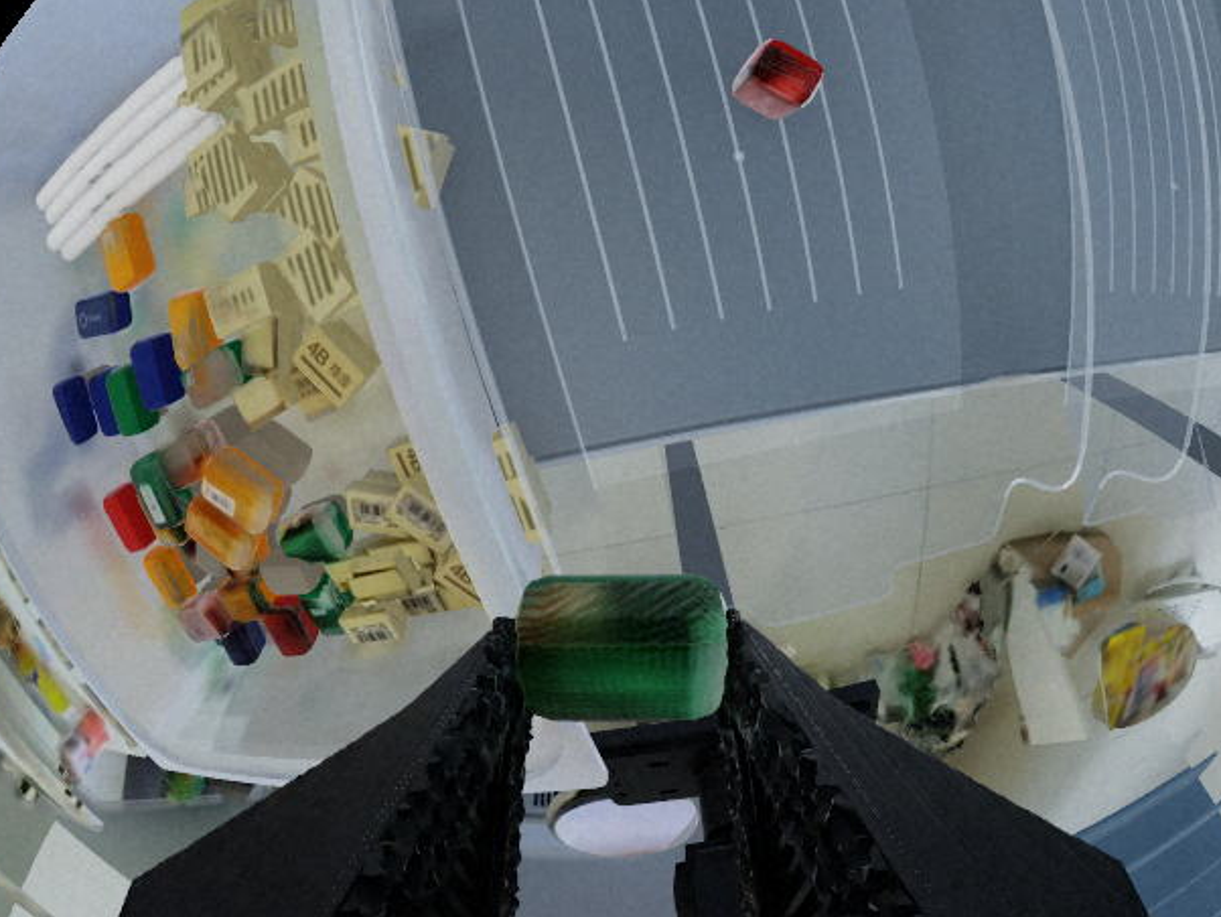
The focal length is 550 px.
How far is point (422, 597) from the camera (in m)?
0.245
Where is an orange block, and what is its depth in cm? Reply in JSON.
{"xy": [138, 258], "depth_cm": 16.1}
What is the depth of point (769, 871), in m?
0.068
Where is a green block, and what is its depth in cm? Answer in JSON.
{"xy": [575, 638], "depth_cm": 8.3}
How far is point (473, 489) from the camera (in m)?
0.124
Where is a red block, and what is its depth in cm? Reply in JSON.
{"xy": [773, 67], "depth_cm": 13.4}
